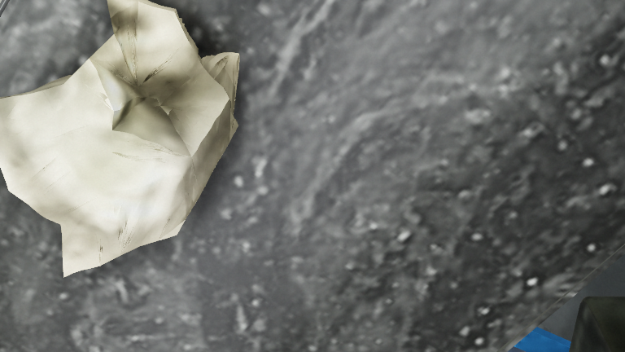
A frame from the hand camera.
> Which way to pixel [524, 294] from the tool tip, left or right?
right
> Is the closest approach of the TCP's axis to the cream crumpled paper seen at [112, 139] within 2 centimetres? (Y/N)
N.
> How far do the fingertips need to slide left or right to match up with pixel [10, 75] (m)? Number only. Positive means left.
0.067
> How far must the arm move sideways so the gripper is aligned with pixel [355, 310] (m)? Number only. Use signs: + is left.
-0.024
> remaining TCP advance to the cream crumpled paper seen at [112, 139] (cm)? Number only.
6.1
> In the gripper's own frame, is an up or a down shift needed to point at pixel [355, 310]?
down
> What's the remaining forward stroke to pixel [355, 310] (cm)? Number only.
9.7
